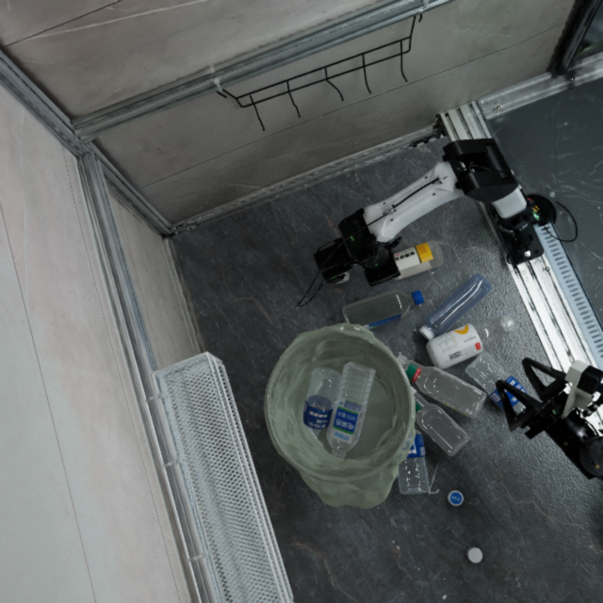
measured depth of the hanging wire basket near (x=200, y=365) ... 1.09 m
the spot at (x=536, y=461) depth value ... 1.34 m
range offset the clear bluish plastic bottle near (x=448, y=312) behind the spot at (x=57, y=206) ... 0.39 m
viewer distance to the green bin near (x=376, y=433) ... 1.39 m
